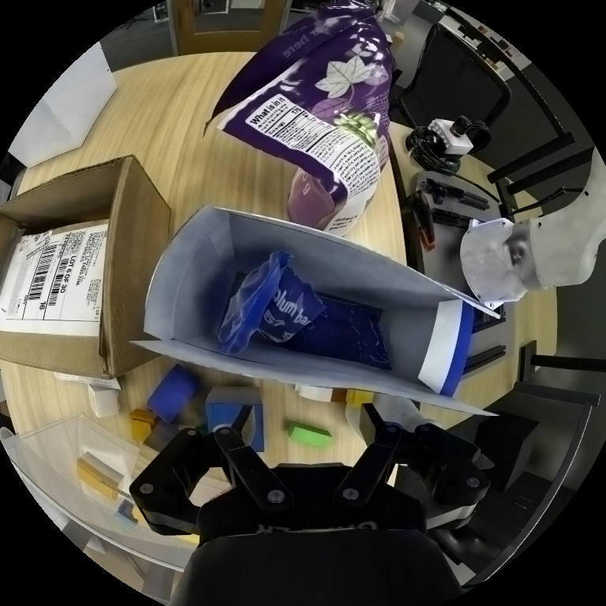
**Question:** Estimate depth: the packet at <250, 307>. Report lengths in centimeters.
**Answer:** Approximately 9.6 centimetres.

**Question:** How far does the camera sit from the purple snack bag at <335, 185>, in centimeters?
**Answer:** It's 14.3 centimetres away.

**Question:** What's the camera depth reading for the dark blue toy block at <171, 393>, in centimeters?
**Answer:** Roughly 18.5 centimetres from the viewpoint.

